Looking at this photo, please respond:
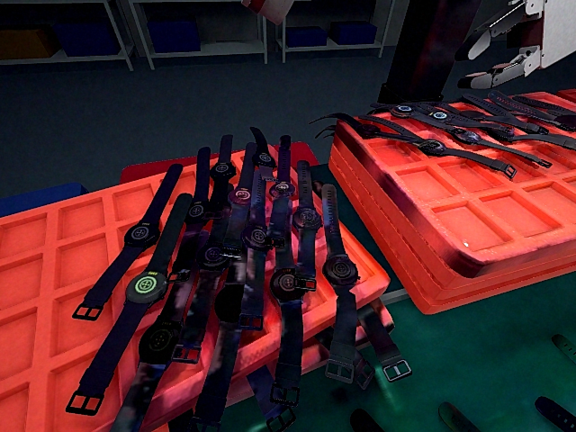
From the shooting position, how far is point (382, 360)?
0.863ft

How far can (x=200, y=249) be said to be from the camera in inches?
12.37

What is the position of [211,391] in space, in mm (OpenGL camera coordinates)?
(-65, -152, -221)

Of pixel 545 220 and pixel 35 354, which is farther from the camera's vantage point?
pixel 545 220

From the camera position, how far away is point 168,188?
0.39 meters

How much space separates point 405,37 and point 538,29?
289 mm

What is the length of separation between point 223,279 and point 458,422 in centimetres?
29.5

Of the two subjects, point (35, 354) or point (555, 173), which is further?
point (555, 173)

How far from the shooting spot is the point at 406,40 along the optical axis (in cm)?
70.6

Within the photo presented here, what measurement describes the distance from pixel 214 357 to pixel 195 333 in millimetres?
31

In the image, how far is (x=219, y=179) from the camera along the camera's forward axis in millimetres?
409

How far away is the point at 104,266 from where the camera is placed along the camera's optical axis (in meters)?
0.32

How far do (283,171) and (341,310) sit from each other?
244 millimetres

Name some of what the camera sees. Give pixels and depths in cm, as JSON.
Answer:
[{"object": "black watch", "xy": [360, 418], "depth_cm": 26.9}, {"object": "tray", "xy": [429, 284], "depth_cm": 30.8}, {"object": "smartwatch", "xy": [282, 284], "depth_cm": 29.1}]

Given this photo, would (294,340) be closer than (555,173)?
Yes

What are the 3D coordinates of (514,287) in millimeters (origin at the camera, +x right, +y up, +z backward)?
(307, -97, -348)

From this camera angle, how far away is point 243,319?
10.56 inches

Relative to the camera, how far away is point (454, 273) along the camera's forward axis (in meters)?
0.28
